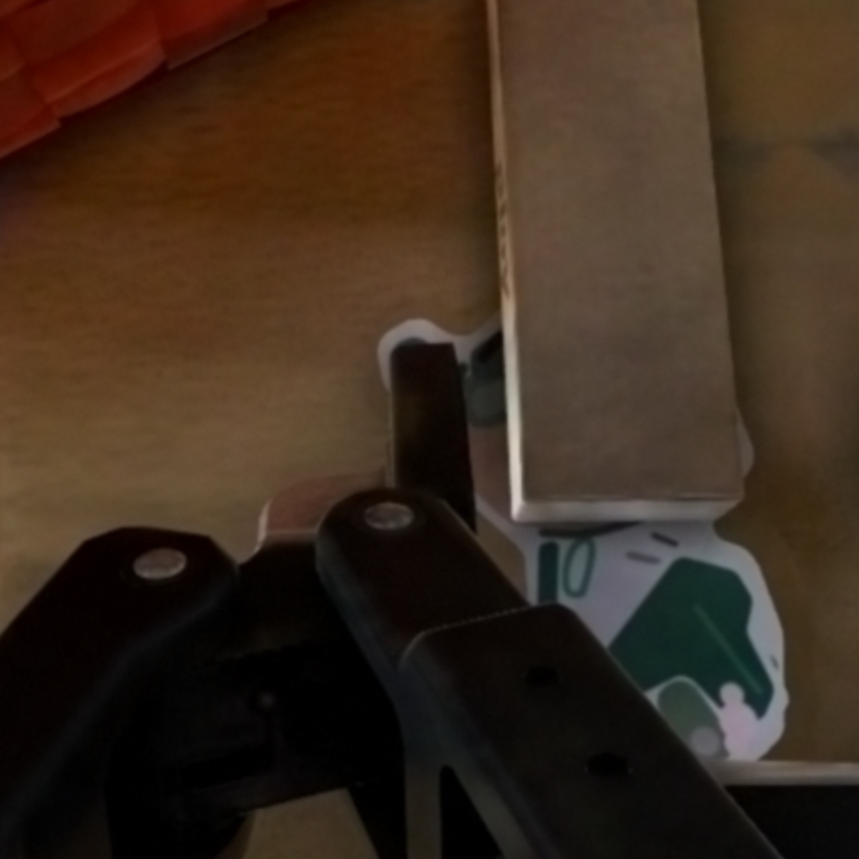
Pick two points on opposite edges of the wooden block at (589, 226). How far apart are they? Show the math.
Physical size ~ 2.6 cm
Opposite edges: (497, 231), (717, 220)
Size in the image = sqrt((717 - 497)**2 + (231 - 220)**2) = 220 px
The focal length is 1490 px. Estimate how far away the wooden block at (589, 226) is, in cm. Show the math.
Depth = focal length * physical size / size in the image = 1490 * 2.6 / 220 = 17.6 cm
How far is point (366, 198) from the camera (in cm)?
19.6
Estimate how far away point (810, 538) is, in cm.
18.0
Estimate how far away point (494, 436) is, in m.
0.186
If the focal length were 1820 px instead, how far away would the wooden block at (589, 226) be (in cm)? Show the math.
Depth = focal length * physical size / size in the image = 1820 * 2.6 / 220 = 21.5 cm
